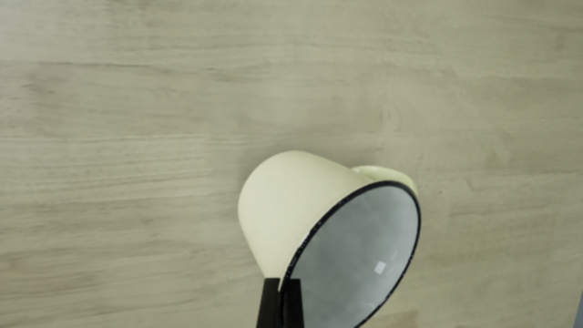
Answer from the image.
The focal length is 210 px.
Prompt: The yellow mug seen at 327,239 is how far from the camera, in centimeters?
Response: 17.8 centimeters

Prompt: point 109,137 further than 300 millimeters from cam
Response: nope

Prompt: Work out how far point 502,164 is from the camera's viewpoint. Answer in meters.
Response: 0.231 meters

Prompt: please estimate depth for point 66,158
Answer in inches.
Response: 6.3 inches

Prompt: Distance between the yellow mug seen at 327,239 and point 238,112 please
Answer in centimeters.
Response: 12.8 centimeters

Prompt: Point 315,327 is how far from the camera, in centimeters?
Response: 11.6 centimeters

